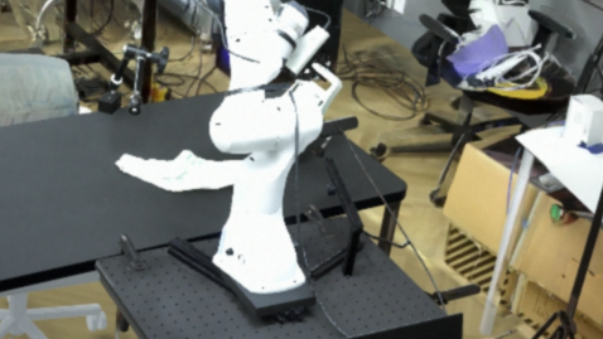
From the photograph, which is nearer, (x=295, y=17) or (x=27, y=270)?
(x=27, y=270)

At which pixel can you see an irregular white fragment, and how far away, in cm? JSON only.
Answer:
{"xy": [192, 166], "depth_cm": 349.0}

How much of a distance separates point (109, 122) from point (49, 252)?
0.69 m

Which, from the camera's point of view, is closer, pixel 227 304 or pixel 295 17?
pixel 227 304

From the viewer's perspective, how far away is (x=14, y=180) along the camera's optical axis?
335.7 cm

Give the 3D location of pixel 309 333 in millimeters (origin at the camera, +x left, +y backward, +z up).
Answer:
(-18, -2912, -353)

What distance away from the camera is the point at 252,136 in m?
2.84

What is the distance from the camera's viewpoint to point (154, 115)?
377.8 centimetres

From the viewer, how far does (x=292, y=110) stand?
2.88m

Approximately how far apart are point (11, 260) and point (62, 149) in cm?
55.5

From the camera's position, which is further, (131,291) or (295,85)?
(295,85)

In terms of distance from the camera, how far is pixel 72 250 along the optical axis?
10.206 ft

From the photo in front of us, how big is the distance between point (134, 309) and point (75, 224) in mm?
388

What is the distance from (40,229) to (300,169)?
761 mm

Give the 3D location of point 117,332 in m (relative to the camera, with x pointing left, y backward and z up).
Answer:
(0.435, -3.204, -0.385)

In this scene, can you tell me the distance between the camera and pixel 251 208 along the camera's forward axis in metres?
2.95

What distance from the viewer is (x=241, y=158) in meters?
3.62

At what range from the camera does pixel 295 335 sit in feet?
9.51
